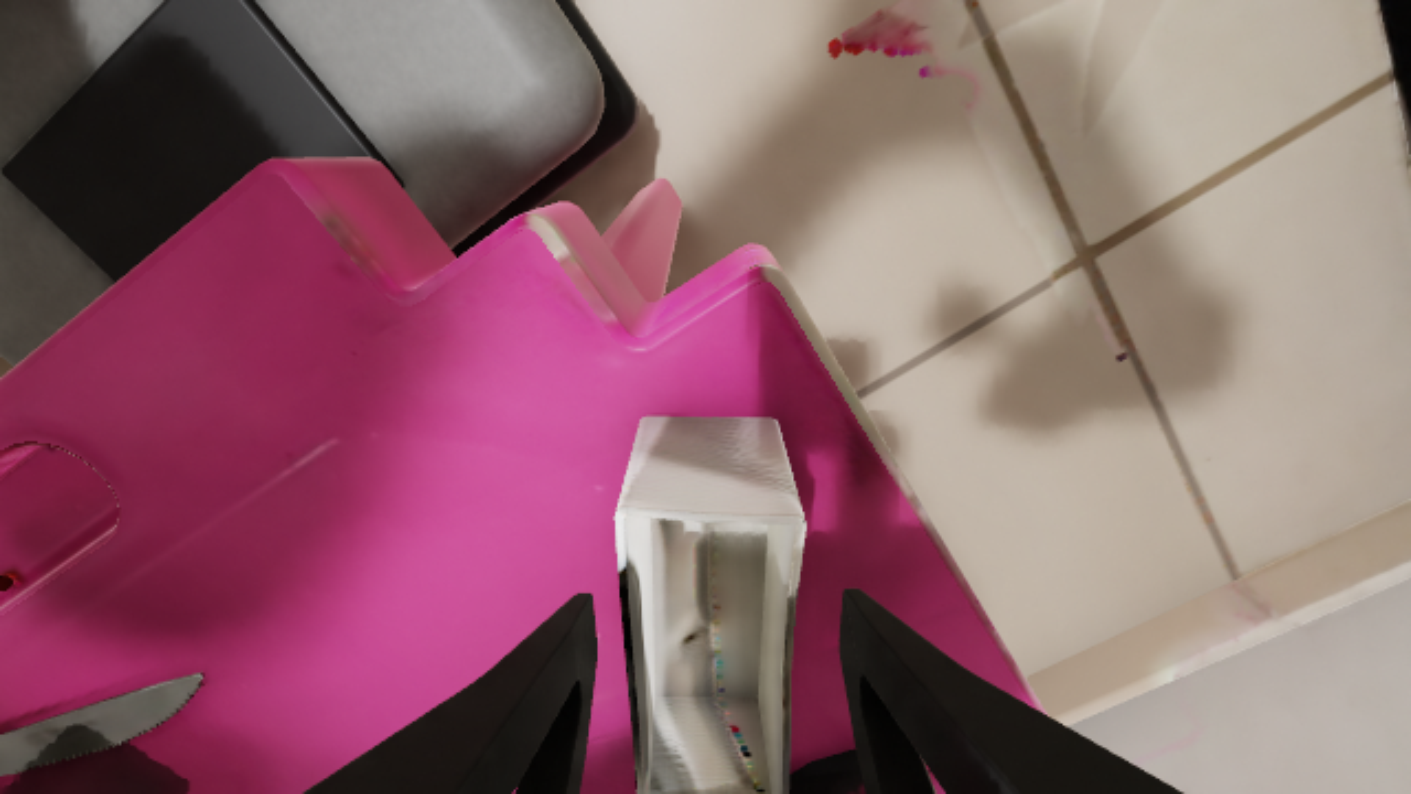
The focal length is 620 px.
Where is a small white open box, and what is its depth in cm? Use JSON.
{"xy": [697, 598], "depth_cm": 15.8}
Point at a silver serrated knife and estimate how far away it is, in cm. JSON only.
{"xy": [124, 724], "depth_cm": 17.5}
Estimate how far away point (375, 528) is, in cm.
15.4
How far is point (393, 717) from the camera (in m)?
0.177
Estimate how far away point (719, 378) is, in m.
0.139
